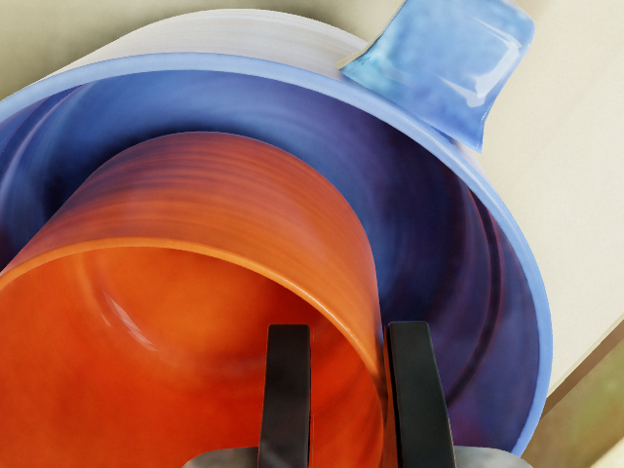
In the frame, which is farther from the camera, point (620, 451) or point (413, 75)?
point (620, 451)

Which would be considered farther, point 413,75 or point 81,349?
point 81,349

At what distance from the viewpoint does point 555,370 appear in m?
0.190

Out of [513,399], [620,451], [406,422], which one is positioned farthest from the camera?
[620,451]

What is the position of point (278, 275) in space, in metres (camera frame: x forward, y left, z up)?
(0.111, 0.005, -0.006)

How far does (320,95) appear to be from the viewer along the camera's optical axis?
0.153 m

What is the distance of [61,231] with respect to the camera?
4.66 inches

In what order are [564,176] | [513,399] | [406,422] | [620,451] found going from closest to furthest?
1. [406,422]
2. [513,399]
3. [564,176]
4. [620,451]

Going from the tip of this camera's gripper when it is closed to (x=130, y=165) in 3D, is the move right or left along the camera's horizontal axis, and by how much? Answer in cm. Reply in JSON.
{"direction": "left", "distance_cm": 3.8}

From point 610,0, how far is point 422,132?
0.063 meters

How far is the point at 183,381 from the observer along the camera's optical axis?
18.3cm

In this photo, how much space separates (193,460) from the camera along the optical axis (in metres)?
0.105

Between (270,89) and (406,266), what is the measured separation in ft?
0.162

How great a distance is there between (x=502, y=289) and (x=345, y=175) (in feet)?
0.131

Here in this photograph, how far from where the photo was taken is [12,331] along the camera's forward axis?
0.145 metres

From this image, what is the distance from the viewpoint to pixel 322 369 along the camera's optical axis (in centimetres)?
17.6

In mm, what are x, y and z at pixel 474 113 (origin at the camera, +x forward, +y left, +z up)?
(112, -23, 17)

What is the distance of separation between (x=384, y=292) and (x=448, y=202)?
26 mm

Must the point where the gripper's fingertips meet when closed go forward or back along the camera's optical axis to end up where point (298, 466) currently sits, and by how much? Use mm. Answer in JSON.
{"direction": "back", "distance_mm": 33}

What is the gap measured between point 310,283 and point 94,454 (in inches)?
2.82

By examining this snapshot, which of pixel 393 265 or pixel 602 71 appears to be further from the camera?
pixel 393 265

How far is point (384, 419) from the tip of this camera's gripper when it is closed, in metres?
0.013

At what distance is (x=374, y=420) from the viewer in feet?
0.452

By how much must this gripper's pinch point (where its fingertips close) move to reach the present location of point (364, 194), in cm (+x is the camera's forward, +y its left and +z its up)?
(3.0, -0.5, 3.1)

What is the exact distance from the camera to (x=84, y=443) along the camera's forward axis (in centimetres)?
15.8

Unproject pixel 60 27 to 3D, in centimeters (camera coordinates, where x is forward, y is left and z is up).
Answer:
(15.5, 4.9, 4.1)

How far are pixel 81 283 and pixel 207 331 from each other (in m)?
0.030
